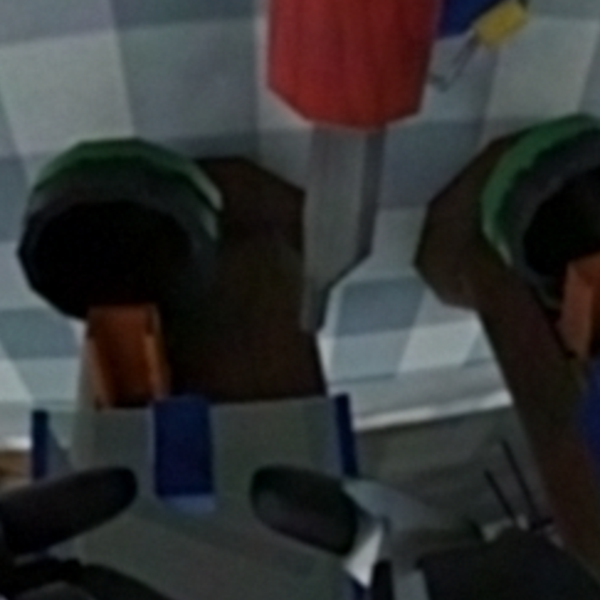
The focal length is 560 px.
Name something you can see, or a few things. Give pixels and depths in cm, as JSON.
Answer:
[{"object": "green ring holder", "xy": [92, 154], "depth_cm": 15.3}, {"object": "orange open channel", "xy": [139, 366], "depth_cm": 18.6}]

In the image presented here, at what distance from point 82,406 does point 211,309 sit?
6.3cm

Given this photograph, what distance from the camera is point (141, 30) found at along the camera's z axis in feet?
0.629

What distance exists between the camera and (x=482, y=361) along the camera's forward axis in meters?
0.429

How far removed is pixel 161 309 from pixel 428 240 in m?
0.165

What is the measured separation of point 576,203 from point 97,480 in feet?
0.683

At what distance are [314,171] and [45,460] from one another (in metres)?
0.113

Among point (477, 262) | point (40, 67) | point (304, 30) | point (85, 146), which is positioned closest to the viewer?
point (304, 30)

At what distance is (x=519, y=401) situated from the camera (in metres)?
0.243

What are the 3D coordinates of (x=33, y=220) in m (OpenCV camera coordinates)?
(-0.078, -0.022, 0.151)

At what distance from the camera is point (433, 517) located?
10.1 centimetres

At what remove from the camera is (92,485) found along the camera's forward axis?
0.108m

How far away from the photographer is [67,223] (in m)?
0.184

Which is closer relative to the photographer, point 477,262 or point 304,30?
point 304,30

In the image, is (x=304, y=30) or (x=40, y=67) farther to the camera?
(x=40, y=67)

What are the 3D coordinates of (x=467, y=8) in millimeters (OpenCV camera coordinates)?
(60, -97, 168)

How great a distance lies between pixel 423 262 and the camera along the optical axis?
31.3cm

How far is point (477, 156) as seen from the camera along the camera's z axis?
0.266 metres
